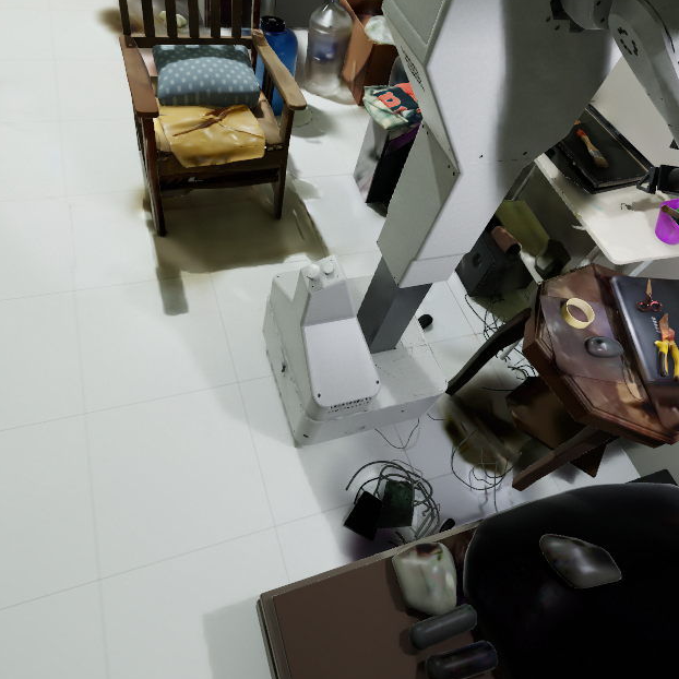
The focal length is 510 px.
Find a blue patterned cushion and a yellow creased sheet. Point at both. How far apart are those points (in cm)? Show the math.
Blue patterned cushion: at (180, 71), depth ≈ 188.8 cm
Yellow creased sheet: at (186, 124), depth ≈ 186.9 cm
Offset across the image ≈ 20.8 cm
Depth offset = 188.8 − 186.9 = 1.9 cm
Straight-line distance = √(offset across the image² + depth offset²) = √(20.8² + 1.9²) = 20.9 cm
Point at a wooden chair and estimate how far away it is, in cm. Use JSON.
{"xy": [150, 133], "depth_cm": 171.7}
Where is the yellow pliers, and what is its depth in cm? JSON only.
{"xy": [662, 357], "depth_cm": 129.0}
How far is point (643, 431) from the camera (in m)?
1.259
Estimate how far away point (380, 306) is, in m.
1.469
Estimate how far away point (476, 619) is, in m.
1.238
